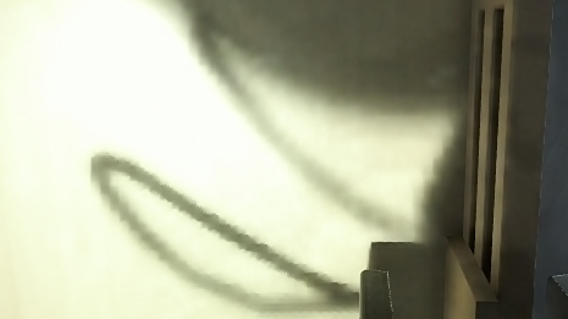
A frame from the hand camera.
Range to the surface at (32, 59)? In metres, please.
The depth is 0.178 m.
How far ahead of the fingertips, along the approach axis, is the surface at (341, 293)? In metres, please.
0.024 m more.
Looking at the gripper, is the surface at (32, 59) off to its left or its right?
Left, judging by the image.
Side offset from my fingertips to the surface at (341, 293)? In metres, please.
Just about 0.035 m left.
